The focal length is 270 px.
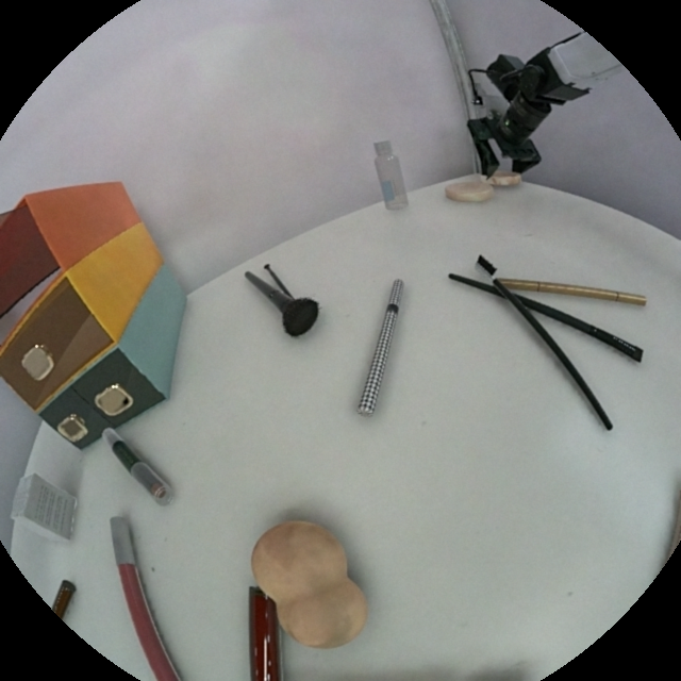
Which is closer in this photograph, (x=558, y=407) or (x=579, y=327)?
(x=558, y=407)

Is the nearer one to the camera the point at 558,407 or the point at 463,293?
the point at 558,407

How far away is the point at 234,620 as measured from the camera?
0.076 m

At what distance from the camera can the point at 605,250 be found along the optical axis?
0.621 feet

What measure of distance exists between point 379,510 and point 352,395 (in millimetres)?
74

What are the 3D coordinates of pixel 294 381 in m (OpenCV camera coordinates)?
(-0.033, 0.029, 0.191)

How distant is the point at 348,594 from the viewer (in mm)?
67

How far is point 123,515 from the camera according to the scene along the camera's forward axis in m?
0.132

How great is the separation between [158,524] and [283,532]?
12.2 cm

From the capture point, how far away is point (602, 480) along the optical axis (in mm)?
76

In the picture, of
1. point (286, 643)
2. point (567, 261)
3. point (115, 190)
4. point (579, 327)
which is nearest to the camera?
point (286, 643)

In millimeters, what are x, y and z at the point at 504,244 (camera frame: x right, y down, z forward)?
(179, -105, 246)

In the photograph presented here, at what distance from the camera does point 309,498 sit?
0.409ft

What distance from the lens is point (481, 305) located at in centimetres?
19.0

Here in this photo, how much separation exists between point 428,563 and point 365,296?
0.208 meters

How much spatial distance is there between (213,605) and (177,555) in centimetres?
4.1

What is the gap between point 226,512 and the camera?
12.7 cm
